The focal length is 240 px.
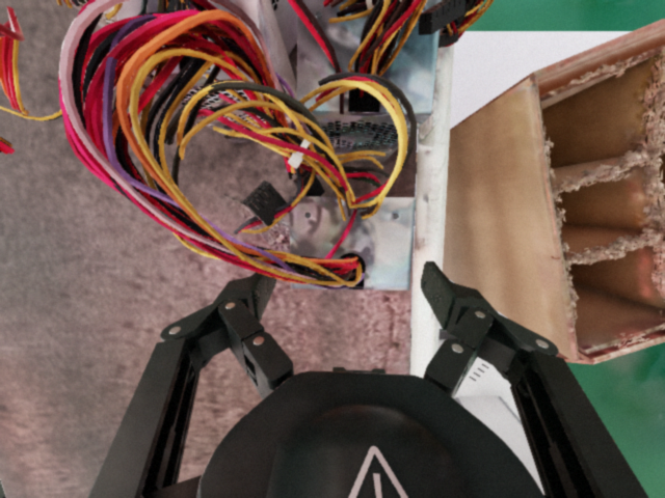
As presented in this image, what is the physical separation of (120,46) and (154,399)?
10.4 cm

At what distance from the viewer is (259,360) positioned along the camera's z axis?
8.1 centimetres

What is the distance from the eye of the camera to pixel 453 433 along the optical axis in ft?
0.20

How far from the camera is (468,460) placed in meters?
0.06

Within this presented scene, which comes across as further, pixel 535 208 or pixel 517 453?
pixel 517 453

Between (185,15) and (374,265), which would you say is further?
(374,265)

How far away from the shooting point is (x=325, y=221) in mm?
156

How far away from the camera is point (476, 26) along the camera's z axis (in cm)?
90.7

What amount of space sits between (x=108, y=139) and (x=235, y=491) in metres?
0.10

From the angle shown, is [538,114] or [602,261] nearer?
[538,114]

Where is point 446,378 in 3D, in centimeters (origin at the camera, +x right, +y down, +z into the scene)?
(3.7, 4.2, 7.7)

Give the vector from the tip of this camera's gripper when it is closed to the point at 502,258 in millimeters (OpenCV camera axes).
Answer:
(195, 4, 114)

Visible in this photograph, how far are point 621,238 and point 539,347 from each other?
0.24 m

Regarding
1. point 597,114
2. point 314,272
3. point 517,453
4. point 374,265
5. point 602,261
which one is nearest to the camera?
point 314,272

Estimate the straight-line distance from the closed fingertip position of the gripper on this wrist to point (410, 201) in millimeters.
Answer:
58

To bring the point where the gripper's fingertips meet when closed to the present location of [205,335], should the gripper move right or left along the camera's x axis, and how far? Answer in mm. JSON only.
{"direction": "left", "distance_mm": 64}

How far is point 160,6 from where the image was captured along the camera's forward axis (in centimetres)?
11.9

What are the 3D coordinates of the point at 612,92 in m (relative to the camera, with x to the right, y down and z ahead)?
(0.270, -0.151, 0.227)

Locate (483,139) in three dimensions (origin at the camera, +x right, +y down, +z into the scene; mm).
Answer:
(163, -118, 254)

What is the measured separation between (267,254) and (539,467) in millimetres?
118

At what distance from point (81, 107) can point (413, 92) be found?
15.2 centimetres

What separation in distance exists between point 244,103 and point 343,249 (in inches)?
3.90

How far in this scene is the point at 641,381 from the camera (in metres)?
1.15

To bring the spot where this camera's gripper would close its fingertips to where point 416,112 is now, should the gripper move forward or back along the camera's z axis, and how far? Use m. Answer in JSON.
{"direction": "back", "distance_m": 0.027}

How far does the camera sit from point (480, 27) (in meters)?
0.91

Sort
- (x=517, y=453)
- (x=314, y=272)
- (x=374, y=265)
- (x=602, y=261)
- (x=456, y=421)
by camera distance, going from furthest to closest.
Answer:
(x=517, y=453), (x=602, y=261), (x=374, y=265), (x=314, y=272), (x=456, y=421)

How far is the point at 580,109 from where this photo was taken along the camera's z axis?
257 mm
